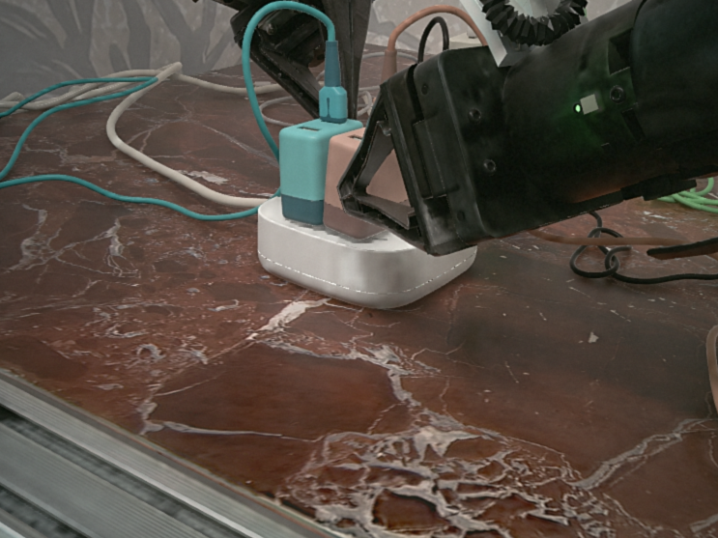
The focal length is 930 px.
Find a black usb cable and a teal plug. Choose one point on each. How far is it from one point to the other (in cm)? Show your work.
Black usb cable: pixel (615, 269), depth ~ 48.7 cm
Teal plug: pixel (305, 203), depth ~ 44.9 cm
Offset across the image ~ 16.3 cm
Depth offset = 48.7 - 44.9 = 3.8 cm
Straight-line distance = sqrt(offset across the image**2 + depth offset**2) = sqrt(16.3**2 + 3.8**2) = 16.7 cm
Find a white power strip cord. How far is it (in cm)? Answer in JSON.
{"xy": [167, 172], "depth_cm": 59.7}
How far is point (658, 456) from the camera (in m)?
0.343
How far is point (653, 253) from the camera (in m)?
0.325
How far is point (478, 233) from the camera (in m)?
0.312
